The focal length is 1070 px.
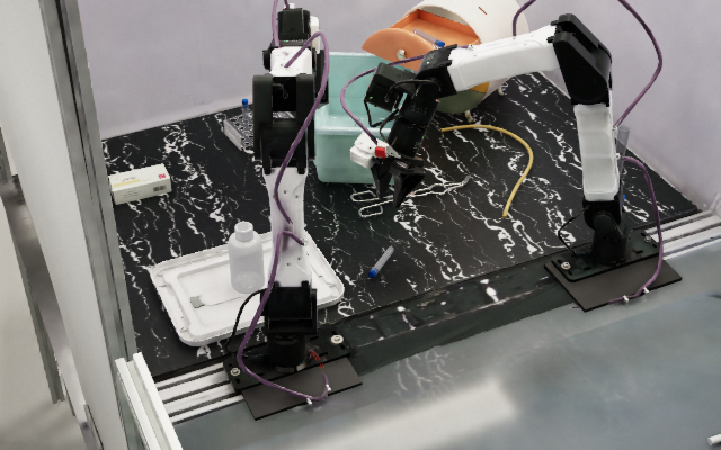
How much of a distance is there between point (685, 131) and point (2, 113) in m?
1.24

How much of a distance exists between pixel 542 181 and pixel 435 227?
0.868 feet

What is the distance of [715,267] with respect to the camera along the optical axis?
192.2 cm

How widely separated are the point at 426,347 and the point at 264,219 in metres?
0.44

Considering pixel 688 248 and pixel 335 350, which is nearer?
pixel 335 350

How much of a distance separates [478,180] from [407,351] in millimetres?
500

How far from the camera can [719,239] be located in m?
1.99

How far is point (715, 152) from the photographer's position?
1.99 m

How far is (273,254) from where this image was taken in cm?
162.6

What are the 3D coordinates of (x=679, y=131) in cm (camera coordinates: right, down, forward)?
(61.6, -18.1, 206.7)

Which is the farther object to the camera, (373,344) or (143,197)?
(143,197)

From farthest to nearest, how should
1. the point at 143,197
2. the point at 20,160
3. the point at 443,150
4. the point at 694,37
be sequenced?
the point at 443,150, the point at 143,197, the point at 694,37, the point at 20,160

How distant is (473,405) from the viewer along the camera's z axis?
1.66 m

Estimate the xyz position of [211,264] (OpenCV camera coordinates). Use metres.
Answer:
(-0.265, 0.071, 1.904)

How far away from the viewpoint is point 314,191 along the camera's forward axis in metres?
2.09

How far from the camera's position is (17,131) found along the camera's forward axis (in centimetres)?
145.3

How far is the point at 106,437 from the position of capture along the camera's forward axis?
4.969ft
